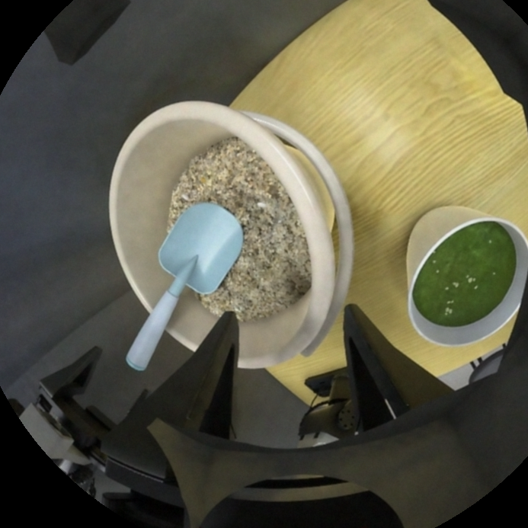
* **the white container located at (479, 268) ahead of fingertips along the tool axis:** 4.1cm.
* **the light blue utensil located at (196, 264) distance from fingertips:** 15.4cm.
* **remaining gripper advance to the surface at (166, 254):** 10.2cm.
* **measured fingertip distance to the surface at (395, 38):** 31.9cm.
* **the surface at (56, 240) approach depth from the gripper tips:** 12.2cm.
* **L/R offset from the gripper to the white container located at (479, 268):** Right: 18.1cm.
